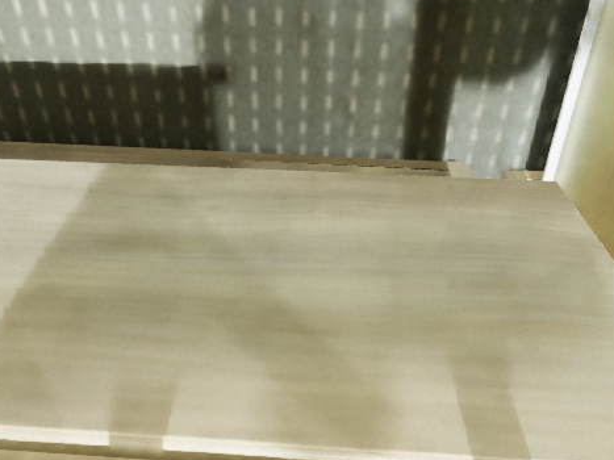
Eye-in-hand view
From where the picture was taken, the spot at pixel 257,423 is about 140mm away.
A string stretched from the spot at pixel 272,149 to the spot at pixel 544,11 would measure 290mm.
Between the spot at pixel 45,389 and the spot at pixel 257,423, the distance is 61mm.
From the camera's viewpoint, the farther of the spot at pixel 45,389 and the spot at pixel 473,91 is the spot at pixel 473,91.
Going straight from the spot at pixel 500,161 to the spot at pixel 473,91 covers 84mm.
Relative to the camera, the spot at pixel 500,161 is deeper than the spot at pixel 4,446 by 420mm.
